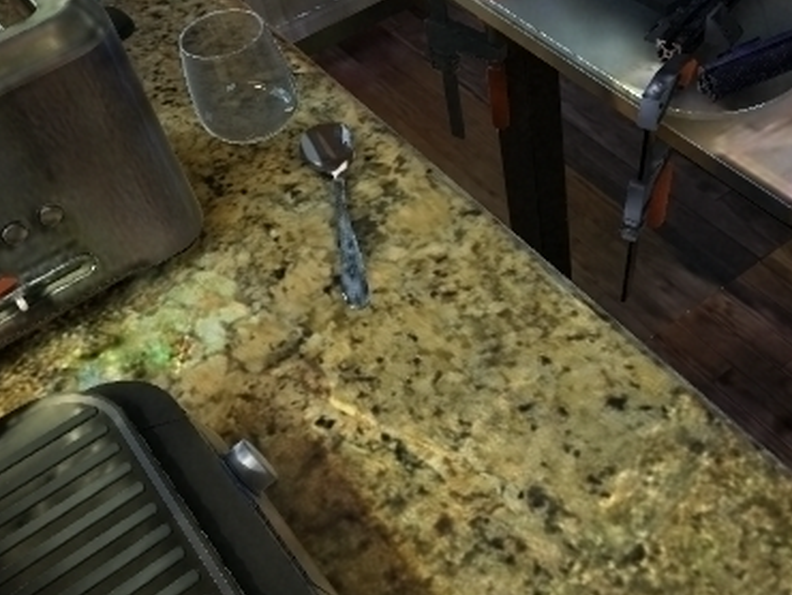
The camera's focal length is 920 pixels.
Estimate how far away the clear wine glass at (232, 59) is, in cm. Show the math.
Actual span ≈ 10.8 cm
Edges: (217, 11), (260, 141)
Span in pixels = √((260 - 217)² + (141 - 11)²) = 137 px
Distance from the camera = focal length × actual span / span in pixels = 920 × 10.8 / 137 = 72.5 cm
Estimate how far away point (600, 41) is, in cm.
85.7
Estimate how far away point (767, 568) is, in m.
0.488
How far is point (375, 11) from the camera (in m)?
2.501
